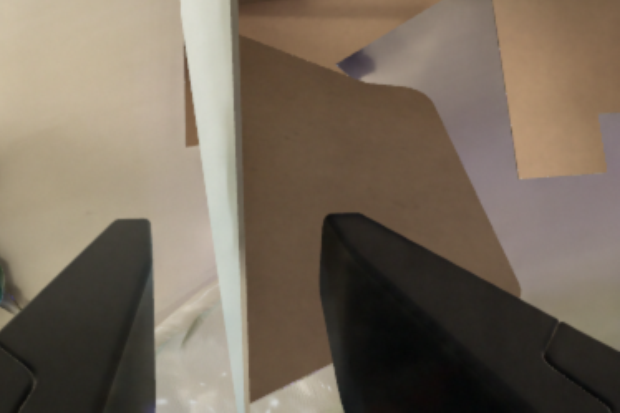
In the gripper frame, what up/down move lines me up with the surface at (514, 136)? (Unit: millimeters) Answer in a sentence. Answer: For the arm to point straight at the surface at (514, 136), its up/down shift in gripper coordinates is 36 millimetres down.
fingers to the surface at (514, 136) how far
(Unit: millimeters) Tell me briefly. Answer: Around 150 millimetres, I'd say.
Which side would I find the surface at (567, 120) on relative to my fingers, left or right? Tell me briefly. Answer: Right, that's it.
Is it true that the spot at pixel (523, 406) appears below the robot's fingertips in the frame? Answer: Yes.
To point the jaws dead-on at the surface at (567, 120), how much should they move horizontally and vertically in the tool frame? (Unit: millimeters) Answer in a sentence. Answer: Move the gripper 97 millimetres to the right and 34 millimetres down.
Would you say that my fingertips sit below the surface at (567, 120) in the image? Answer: Yes.
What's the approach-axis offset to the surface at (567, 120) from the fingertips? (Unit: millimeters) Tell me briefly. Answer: 123 millimetres in the pointing direction.
